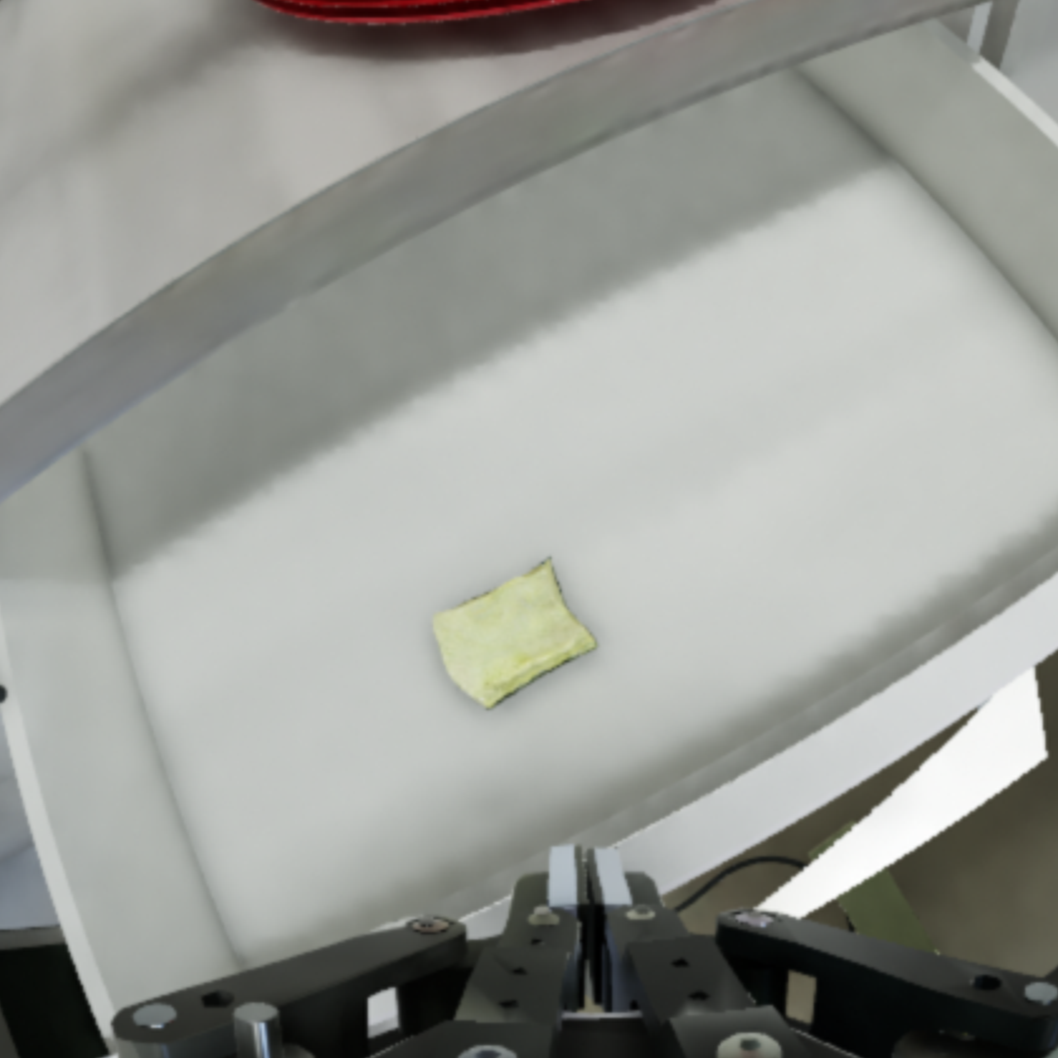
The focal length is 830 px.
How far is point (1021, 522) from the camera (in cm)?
36.2
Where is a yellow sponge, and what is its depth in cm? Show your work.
Position in the image: (535, 625)
Endpoints: (448, 669), (566, 604)
Size in pixels = sqrt((566 - 448)**2 + (669 - 604)**2) = 135 px
True size ~ 6.1 cm
Distance from the camera = focal length * true size / size in pixels = 830 * 6.1 / 135 = 37.5 cm
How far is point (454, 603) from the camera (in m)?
0.399
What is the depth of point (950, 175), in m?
0.396
